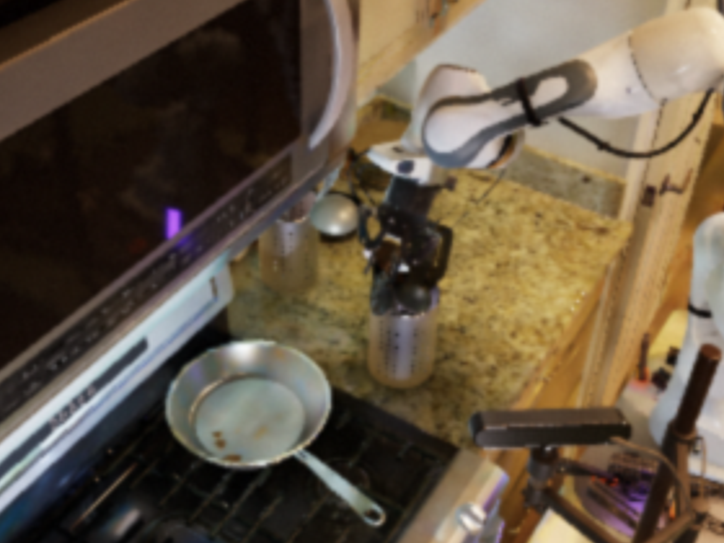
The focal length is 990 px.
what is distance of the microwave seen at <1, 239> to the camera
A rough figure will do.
3 ft from the camera.
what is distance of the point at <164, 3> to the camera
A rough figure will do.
3 ft from the camera.
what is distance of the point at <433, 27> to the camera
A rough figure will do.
5 ft from the camera.
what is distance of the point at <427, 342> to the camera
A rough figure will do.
6 ft from the camera.
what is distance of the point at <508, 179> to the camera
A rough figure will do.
7 ft from the camera.
